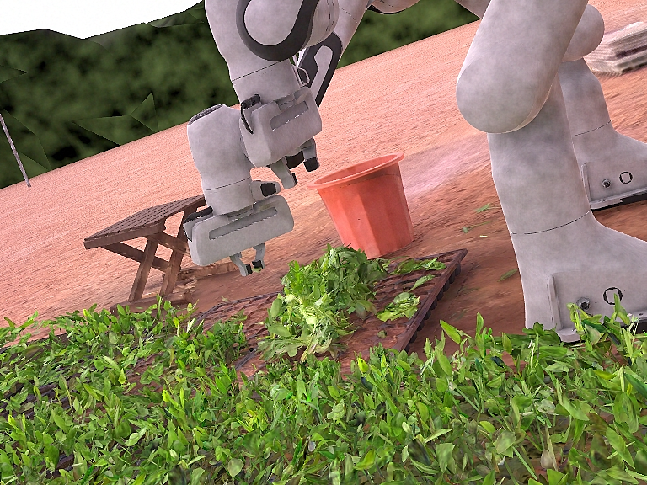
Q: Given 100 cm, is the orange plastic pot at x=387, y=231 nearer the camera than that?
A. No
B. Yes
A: A. No
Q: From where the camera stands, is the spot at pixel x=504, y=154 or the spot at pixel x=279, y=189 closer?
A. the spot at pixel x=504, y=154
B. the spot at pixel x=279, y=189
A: A. the spot at pixel x=504, y=154
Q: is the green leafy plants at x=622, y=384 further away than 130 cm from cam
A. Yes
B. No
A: B. No
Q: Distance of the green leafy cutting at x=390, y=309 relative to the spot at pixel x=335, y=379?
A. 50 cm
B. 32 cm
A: B. 32 cm
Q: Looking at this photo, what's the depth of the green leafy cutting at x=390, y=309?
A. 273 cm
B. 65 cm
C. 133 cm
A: C. 133 cm
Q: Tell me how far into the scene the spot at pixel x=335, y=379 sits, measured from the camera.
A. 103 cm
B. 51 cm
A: A. 103 cm
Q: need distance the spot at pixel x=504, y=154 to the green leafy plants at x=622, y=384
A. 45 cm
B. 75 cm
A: A. 45 cm
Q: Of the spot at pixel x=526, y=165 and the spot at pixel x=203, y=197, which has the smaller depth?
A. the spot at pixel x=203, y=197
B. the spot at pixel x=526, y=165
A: B. the spot at pixel x=526, y=165
